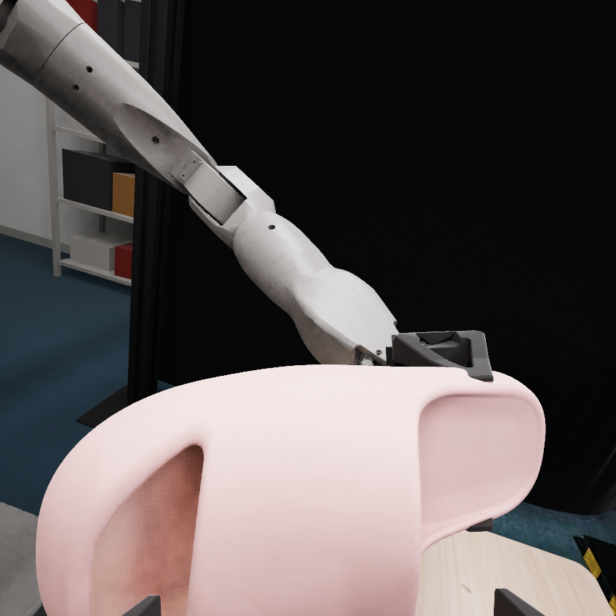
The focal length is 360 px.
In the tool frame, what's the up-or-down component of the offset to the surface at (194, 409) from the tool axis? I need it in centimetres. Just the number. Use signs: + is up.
+4.1

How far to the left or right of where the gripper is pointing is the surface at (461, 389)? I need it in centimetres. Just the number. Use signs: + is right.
+7.0

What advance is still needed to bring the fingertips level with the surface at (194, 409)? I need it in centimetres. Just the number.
4.3

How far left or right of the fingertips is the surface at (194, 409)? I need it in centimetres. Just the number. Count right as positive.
-5.0

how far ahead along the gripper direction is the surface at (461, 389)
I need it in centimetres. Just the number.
9.3

